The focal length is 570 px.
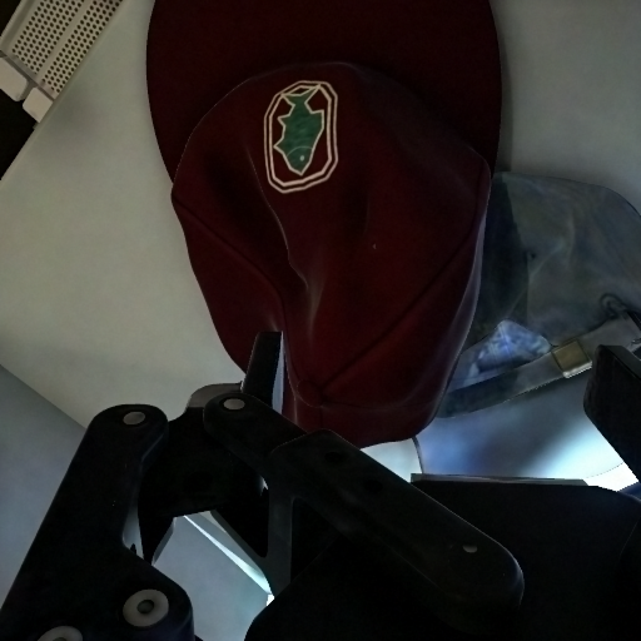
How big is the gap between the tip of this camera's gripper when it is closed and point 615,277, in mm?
164

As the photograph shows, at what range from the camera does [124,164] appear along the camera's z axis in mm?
338

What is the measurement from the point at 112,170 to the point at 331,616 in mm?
325

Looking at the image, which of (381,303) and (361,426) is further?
(361,426)

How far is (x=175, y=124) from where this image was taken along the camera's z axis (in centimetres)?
31.4

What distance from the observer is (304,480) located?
87mm

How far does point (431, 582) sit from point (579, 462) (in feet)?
1.196

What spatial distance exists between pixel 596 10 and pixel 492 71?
5.2cm

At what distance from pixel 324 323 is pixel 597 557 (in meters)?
0.159

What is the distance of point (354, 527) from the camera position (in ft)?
0.261

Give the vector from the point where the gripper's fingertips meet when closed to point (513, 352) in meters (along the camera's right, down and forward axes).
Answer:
(0.092, 0.012, 0.192)

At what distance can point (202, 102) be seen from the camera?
30.3 centimetres

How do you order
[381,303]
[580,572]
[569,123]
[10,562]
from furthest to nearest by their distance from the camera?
[10,562]
[569,123]
[381,303]
[580,572]

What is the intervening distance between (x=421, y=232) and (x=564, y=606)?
170 mm

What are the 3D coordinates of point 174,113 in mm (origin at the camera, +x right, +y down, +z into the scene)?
(-80, -114, 311)

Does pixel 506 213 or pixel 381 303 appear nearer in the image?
pixel 381 303

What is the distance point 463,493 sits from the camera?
3.69 inches

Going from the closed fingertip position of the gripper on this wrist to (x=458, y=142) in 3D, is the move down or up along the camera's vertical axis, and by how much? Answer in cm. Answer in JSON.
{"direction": "up", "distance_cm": 9.6}

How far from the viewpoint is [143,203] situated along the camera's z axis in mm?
350

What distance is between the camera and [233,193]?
29.6 cm

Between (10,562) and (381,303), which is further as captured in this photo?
(10,562)

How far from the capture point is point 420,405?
26.8cm

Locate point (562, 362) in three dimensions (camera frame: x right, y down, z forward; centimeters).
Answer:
(13.8, 2.4, 32.1)

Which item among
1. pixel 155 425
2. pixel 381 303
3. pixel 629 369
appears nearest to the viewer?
pixel 155 425

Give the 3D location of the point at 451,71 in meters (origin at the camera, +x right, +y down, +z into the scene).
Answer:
(0.063, -0.120, 0.273)

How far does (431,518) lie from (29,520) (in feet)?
1.326

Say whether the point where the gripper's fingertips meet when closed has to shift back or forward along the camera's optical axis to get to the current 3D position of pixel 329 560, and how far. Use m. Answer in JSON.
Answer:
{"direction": "back", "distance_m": 0.092}
